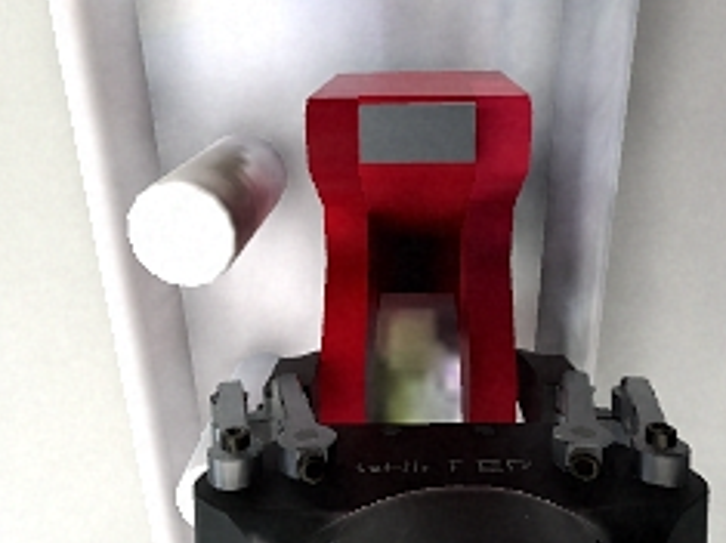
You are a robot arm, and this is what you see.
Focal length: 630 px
[INFO] the white cylinder at (242,174) range from camera: 0.216 m
[INFO] viewer distance to the red tape dispenser at (437,310): 0.196 m
[INFO] farthest of pixel (122,84) and pixel (724,350): pixel (724,350)
[INFO] depth to pixel (403,26): 0.236 m
[INFO] pixel (678,128) depth: 0.245 m
[INFO] pixel (560,365) distance to camera: 0.186 m
